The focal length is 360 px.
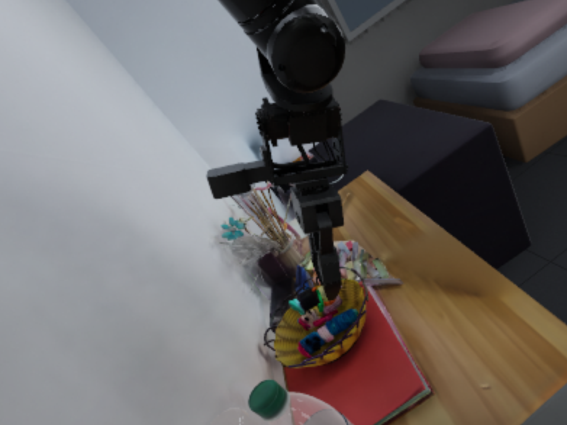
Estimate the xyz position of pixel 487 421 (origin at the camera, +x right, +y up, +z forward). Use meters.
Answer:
(0.242, -0.247, 0.363)

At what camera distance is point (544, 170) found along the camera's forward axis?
174.0 centimetres

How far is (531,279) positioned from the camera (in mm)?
1282

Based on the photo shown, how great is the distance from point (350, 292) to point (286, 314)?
13.8 cm

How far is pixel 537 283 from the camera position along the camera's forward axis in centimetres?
125.0

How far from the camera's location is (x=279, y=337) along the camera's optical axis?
2.207ft

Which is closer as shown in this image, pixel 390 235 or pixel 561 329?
pixel 561 329

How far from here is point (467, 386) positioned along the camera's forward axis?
413mm

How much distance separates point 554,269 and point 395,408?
4.021 ft

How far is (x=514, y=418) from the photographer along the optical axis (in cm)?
34.7

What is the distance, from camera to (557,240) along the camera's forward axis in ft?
4.42

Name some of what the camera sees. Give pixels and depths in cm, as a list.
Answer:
- blue doll (329, 329): 60.7 cm
- black doll (308, 296): 54.7 cm

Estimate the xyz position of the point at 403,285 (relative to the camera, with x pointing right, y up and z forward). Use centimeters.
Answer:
(23.1, -13.9, 64.8)

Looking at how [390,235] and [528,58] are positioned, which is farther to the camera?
[528,58]

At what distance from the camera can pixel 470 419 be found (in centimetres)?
37.8

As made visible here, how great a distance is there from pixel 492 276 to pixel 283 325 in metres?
0.39

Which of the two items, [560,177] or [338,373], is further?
[560,177]

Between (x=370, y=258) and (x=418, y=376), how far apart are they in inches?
13.73
